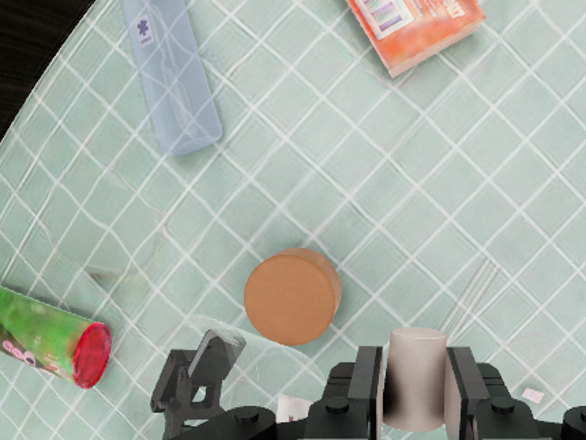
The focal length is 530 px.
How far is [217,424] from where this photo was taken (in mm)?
101

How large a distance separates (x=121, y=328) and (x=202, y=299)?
0.098m

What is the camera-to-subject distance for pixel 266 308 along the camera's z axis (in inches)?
17.01

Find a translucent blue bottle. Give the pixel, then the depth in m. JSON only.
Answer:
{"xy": [162, 74], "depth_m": 0.424}

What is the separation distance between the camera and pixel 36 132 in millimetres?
519

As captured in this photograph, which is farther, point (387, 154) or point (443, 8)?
point (387, 154)

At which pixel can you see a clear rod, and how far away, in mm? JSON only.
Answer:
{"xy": [476, 293], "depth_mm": 424}

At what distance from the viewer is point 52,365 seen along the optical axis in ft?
1.528

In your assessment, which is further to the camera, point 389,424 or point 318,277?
point 318,277

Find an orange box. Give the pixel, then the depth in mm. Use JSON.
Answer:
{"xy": [406, 10], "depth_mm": 377}

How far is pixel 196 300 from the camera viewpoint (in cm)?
49.7

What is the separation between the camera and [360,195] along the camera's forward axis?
456 millimetres

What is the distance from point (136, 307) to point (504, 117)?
38.6cm

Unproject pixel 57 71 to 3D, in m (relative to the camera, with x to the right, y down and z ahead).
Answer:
(-0.246, -0.154, 0.507)

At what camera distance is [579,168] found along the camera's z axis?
414 millimetres

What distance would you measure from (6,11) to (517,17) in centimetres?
62.4

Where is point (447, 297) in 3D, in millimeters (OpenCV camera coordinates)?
(135, 68, 449)

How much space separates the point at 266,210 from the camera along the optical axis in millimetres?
474

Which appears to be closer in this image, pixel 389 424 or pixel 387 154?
pixel 389 424

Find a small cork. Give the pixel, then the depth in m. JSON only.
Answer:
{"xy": [405, 387], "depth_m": 0.138}

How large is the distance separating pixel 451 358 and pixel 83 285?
46.9 centimetres
